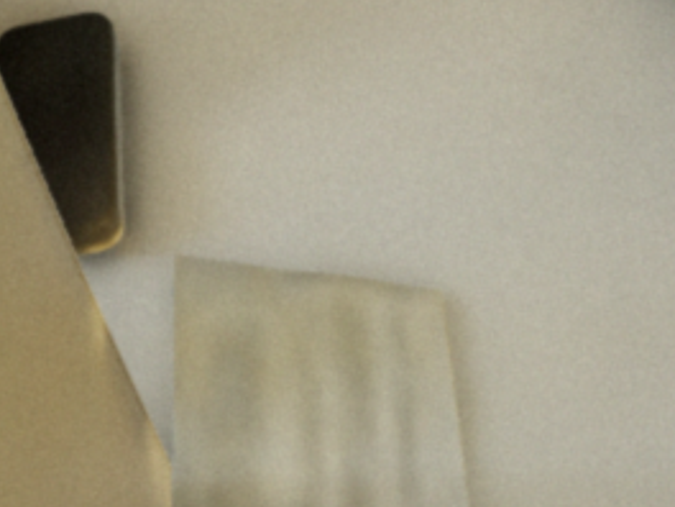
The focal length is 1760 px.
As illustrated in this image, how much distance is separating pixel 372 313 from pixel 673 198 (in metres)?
0.086

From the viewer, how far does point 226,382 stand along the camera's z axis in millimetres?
459

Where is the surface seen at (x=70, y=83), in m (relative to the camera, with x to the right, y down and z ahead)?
(-0.078, -0.050, 0.508)

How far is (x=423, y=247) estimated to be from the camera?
479 mm

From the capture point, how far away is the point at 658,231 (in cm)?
47.4

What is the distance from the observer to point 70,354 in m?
0.338

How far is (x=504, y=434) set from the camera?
1.463ft

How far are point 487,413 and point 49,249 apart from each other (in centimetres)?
15.7

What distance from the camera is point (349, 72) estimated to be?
516 millimetres

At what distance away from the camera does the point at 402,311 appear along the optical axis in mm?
465

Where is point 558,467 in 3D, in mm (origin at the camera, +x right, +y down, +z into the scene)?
(53, 52, 439)

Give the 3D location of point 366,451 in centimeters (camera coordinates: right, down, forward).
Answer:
(0.7, 4.9, 44.4)

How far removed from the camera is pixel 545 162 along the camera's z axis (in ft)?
1.610

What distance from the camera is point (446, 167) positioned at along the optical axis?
49.3 centimetres
